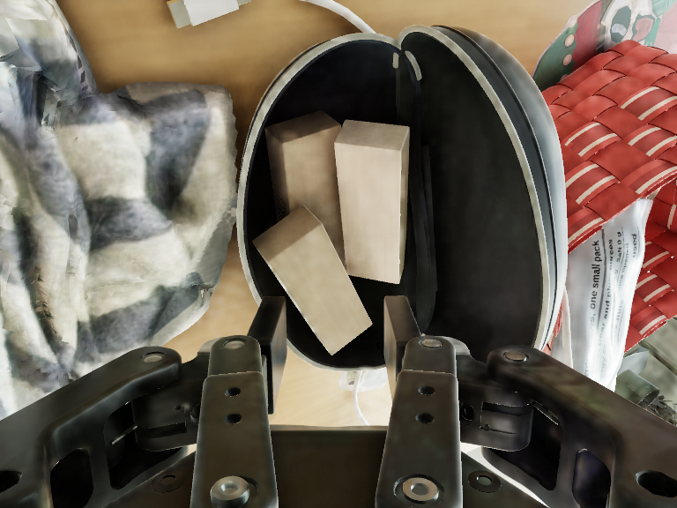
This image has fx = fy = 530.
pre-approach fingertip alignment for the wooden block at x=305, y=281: left 0.012 m, up 0.003 m
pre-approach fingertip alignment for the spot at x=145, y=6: left 0.057 m, up 0.098 m
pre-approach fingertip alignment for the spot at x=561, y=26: right 0.105 m, up 0.105 m
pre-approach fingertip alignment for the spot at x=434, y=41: right 0.034 m, up 0.090 m
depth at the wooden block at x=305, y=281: 0.211 m
